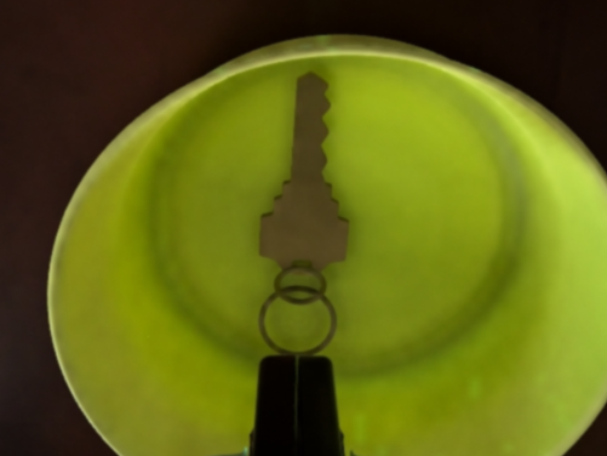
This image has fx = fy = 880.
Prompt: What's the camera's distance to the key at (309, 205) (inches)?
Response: 8.5

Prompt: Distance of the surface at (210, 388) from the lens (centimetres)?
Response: 22.8

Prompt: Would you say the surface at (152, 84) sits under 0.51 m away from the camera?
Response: Yes

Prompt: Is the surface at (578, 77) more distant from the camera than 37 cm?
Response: No

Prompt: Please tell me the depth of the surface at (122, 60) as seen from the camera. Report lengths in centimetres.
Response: 20.5

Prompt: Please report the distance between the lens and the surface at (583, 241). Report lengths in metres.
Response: 0.191

